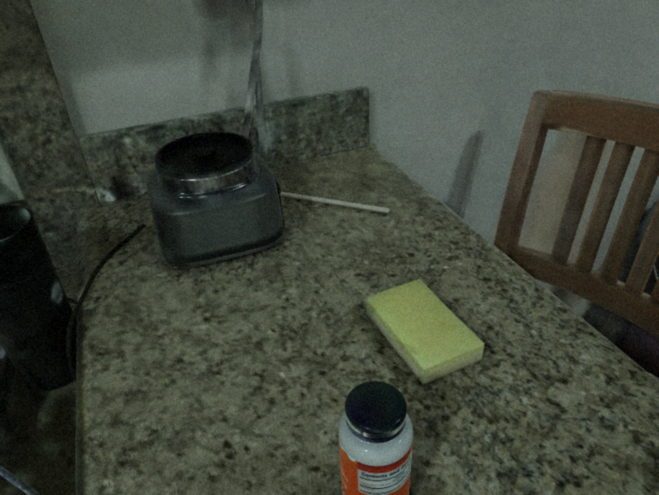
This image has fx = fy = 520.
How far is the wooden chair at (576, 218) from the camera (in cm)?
97.0
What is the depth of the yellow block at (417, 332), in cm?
54.3
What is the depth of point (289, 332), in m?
0.547
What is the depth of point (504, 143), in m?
1.070
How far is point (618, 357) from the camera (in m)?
0.498
